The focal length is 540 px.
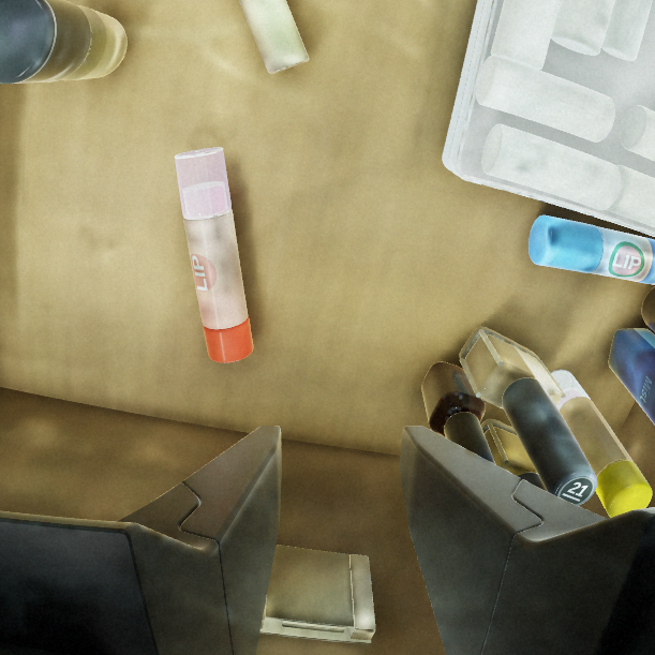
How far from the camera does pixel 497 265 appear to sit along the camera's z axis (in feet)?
0.632

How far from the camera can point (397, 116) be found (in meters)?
0.170

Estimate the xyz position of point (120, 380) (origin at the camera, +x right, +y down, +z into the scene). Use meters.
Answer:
(-0.084, 0.020, 0.210)

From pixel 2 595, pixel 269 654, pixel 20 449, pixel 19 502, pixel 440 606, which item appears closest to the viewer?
pixel 2 595

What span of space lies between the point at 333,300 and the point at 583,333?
10.3cm

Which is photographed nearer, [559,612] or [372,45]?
[559,612]

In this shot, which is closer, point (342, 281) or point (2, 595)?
point (2, 595)

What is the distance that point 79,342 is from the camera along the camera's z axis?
20.2 cm

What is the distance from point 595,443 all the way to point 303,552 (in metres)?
0.105

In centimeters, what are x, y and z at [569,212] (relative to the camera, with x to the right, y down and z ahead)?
(8.8, -4.3, 18.4)

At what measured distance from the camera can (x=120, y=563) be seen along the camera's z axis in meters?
0.035

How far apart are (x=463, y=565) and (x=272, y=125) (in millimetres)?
146

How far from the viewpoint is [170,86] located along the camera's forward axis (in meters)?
0.164

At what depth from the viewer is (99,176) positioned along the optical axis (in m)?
0.175

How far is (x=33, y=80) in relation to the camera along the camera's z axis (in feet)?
0.371

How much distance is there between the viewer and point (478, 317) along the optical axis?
20.2cm
